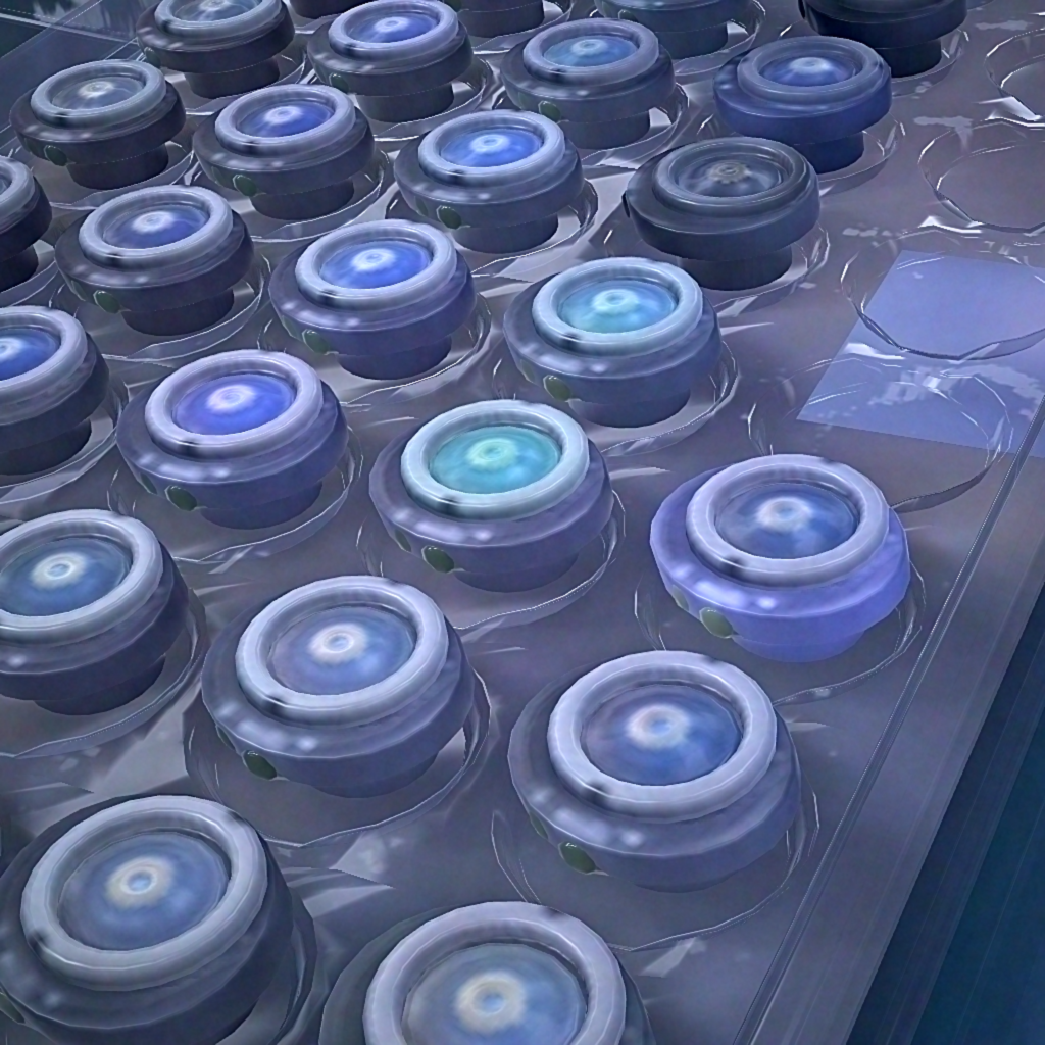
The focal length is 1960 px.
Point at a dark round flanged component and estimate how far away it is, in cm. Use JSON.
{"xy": [97, 125], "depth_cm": 42.5}
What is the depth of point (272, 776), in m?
0.266
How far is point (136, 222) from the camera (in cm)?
38.2
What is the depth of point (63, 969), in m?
0.232
